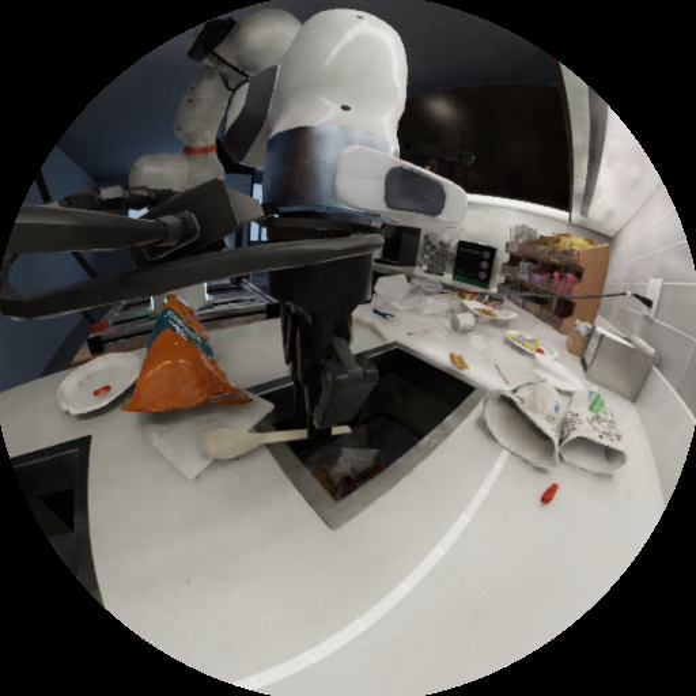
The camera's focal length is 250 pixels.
Estimate the distance that separates the napkin holder at pixel (608, 364) and the clear plastic bag at pixel (409, 299). Answer in cm. Reply in plain English.
A straight line from the napkin holder at pixel (608, 364) to the clear plastic bag at pixel (409, 299) would be 53.2cm long.
From the camera, how far is the crumpled paper cup at pixel (522, 419)? Answer in cm. Reply in plain English.
From the lens, the crumpled paper cup at pixel (522, 419) is about 23.1cm away.
What distance separates the clear plastic bag at pixel (409, 299) from the camera? Answer in cm. Reply in plain English.
The depth of the clear plastic bag at pixel (409, 299) is 61.6cm.
How far is the napkin holder at pixel (608, 364) from where the picture was taken? Answer in cm. Reply in plain English.
The camera sees the napkin holder at pixel (608, 364) at a depth of 31.9cm.
Can you tell how far the beige spoon at pixel (215, 446) is from the camera? Answer in cm. Reply in plain English.
Relative to the camera, the beige spoon at pixel (215, 446) sits at a depth of 18.0cm.
What's the depth to the orange chips bag at pixel (180, 363)? Answer in cm. Reply in plain English.
The camera is separated from the orange chips bag at pixel (180, 363) by 18.7cm.
For this image, determine the depth of point (288, 545). Answer in cm. Reply in plain English.
The z-distance from the camera to point (288, 545) is 11.9cm.
